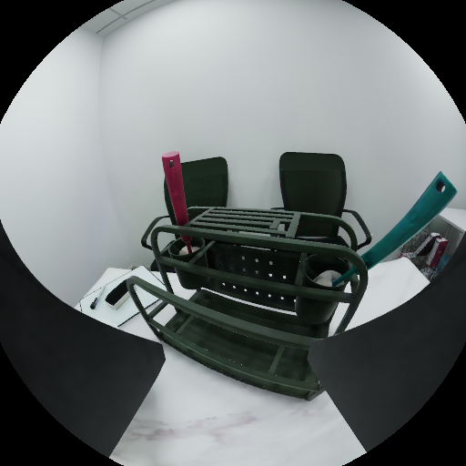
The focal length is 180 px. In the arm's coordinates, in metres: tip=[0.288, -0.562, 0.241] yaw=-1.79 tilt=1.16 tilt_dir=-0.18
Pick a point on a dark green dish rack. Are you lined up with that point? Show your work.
Dark green dish rack: pixel (239, 338)
Where the gripper would land, going straight down: (248, 412)
Gap right in the image ≈ -0.010 m
Gap up in the image ≈ 0.163 m
Image right, in the arm's axes = (cos(yaw), sin(yaw)) = (cos(-1.79), sin(-1.79)) = (-0.217, -0.976)
Image up, in the arm's axes = (-sin(yaw), cos(yaw)) = (0.976, -0.217)
Move = gap right · image right + gap up · image up = -0.010 · (-0.217, -0.976) + 0.163 · (0.976, -0.217) = (0.161, -0.026) m
Target = tip + move = (0.288, -0.562) + (0.161, -0.026) = (0.449, -0.588) m
Distance to move = √(0.161² + (-0.026)²) = 0.163 m
Lined up (within 0.02 m)? 0.163 ≥ 0.02, so no
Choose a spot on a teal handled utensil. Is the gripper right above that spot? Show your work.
Teal handled utensil: pixel (427, 201)
Where the gripper would land, going straight down: (248, 412)
Gap right in the image ≈ 0.158 m
Gap up in the image ≈ 0.042 m
Image right, in the arm's axes = (cos(yaw), sin(yaw)) = (cos(-1.79), sin(-1.79)) = (-0.217, -0.976)
Image up, in the arm's axes = (-sin(yaw), cos(yaw)) = (0.976, -0.217)
Move = gap right · image right + gap up · image up = 0.158 · (-0.217, -0.976) + 0.042 · (0.976, -0.217) = (0.007, -0.163) m
Target = tip + move = (0.288, -0.562) + (0.007, -0.163) = (0.295, -0.725) m
Distance to move = √(0.007² + (-0.163)²) = 0.163 m
Lined up (within 0.02 m)? 0.163 ≥ 0.02, so no
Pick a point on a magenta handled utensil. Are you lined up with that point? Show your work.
Magenta handled utensil: pixel (170, 176)
Where the gripper would land, going straight down: (248, 412)
Gap right in the image ≈ -0.072 m
Gap up in the image ≈ 0.170 m
Image right, in the arm's axes = (cos(yaw), sin(yaw)) = (cos(-1.79), sin(-1.79)) = (-0.217, -0.976)
Image up, in the arm's axes = (-sin(yaw), cos(yaw)) = (0.976, -0.217)
Move = gap right · image right + gap up · image up = -0.072 · (-0.217, -0.976) + 0.170 · (0.976, -0.217) = (0.182, 0.033) m
Target = tip + move = (0.288, -0.562) + (0.182, 0.033) = (0.470, -0.529) m
Distance to move = √(0.182² + 0.033²) = 0.185 m
Lined up (within 0.02 m)? 0.185 ≥ 0.02, so no
